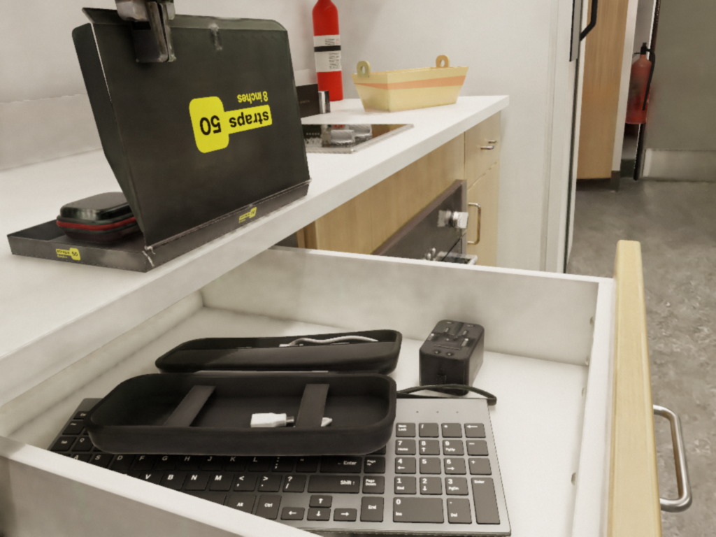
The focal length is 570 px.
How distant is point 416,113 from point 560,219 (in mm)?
738

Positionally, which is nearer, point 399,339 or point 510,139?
point 399,339

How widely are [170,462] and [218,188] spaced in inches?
9.02

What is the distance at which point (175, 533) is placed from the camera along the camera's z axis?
0.302 metres

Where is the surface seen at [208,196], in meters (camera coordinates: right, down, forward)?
(-0.127, -0.061, 0.490)

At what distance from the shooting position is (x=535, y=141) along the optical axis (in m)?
1.782

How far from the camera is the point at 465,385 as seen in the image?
523mm

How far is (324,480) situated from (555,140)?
1.575 metres

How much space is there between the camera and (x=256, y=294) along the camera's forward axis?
71.5cm

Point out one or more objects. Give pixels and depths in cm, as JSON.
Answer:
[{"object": "open black zipper case", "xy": [359, 389], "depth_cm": 49.5}, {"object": "black box", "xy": [248, 159], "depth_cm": 53.8}, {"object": "black travel adapter", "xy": [456, 356], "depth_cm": 52.8}, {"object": "yellow container", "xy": [386, 92], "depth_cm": 138.8}, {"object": "small black case", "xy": [115, 213], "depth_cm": 50.1}, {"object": "red fire extinguisher", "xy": [321, 17], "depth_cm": 175.5}]

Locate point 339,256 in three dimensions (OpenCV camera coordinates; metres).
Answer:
(-0.021, -0.014, 0.647)

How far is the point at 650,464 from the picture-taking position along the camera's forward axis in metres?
0.269

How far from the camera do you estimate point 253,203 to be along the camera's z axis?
54.7 centimetres

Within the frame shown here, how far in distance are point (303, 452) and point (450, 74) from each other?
1.275 metres

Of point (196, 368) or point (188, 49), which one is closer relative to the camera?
point (188, 49)

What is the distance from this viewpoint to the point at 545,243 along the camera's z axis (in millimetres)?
1886

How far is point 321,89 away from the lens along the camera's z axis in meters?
1.839

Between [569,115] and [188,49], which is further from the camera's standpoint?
[569,115]
